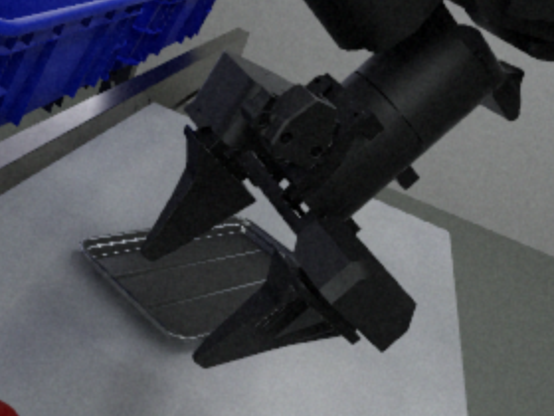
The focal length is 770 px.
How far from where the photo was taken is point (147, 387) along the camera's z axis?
0.561 meters

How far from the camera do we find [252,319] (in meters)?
0.363

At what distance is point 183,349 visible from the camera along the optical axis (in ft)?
2.028

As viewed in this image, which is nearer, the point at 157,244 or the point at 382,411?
the point at 157,244

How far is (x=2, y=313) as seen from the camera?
0.571 meters

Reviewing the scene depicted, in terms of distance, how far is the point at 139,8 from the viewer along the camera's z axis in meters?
0.961

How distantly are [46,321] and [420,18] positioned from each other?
373mm

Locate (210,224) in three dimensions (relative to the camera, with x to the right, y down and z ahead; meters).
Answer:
(-0.040, 0.010, 0.459)

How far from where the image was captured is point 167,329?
0.606 meters

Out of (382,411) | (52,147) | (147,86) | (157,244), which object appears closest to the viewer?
(157,244)

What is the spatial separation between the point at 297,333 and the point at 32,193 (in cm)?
45.5

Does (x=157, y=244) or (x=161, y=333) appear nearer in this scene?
(x=157, y=244)

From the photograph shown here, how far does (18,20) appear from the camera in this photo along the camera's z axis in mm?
635

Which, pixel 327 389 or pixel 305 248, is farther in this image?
pixel 327 389

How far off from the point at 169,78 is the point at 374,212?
37.1cm

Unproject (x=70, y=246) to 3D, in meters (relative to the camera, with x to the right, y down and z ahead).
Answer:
(-0.186, 0.035, 0.690)

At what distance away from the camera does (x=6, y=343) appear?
0.544 meters

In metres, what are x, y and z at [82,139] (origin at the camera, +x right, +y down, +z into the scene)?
(-0.226, -0.079, 0.884)

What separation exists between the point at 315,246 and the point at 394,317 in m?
0.049

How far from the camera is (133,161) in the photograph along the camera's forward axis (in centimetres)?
91.0

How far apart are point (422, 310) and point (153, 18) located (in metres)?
0.568

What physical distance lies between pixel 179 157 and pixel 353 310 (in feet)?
2.191

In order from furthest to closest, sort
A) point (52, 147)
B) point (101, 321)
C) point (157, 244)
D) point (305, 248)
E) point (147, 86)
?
1. point (147, 86)
2. point (52, 147)
3. point (101, 321)
4. point (157, 244)
5. point (305, 248)
